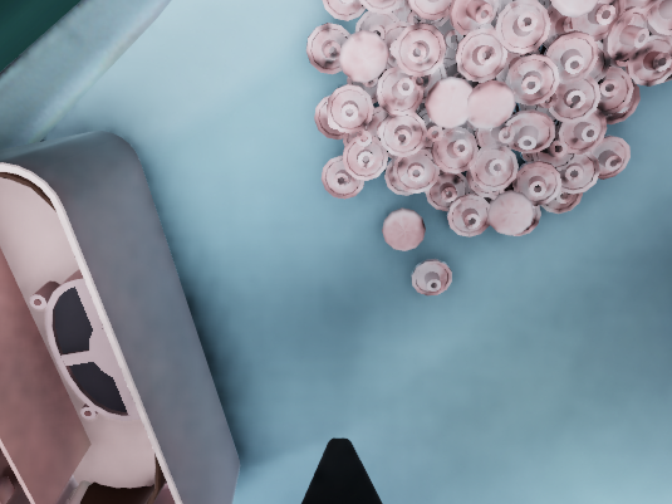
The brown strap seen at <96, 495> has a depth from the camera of 23.8 centimetres.
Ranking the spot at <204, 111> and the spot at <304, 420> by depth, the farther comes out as the spot at <304, 420>.
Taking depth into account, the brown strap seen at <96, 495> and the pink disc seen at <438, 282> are 18.6 centimetres apart.
